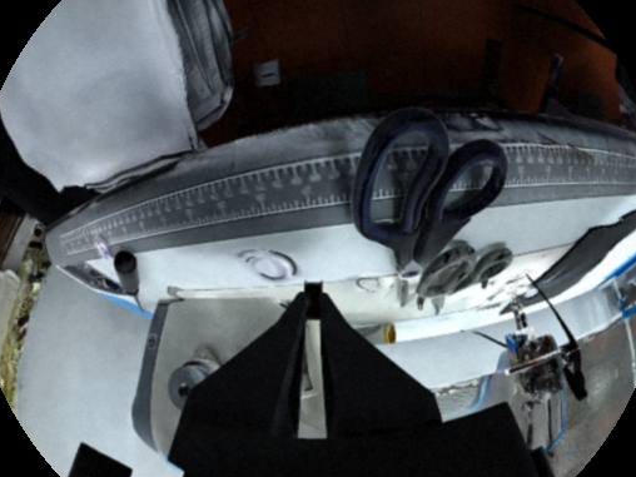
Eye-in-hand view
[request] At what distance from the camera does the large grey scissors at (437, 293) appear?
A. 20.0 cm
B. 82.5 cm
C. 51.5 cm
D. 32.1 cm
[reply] A.
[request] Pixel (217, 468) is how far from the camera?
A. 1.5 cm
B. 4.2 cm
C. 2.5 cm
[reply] C.
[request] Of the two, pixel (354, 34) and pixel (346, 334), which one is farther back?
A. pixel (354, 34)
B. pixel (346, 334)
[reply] A.
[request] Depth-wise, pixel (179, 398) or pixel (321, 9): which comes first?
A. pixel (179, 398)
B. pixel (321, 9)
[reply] A.
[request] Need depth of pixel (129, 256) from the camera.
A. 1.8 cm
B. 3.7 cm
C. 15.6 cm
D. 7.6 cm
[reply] C.
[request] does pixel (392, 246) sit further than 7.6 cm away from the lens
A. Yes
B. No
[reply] A.
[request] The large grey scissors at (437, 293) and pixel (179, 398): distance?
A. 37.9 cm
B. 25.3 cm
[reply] B.
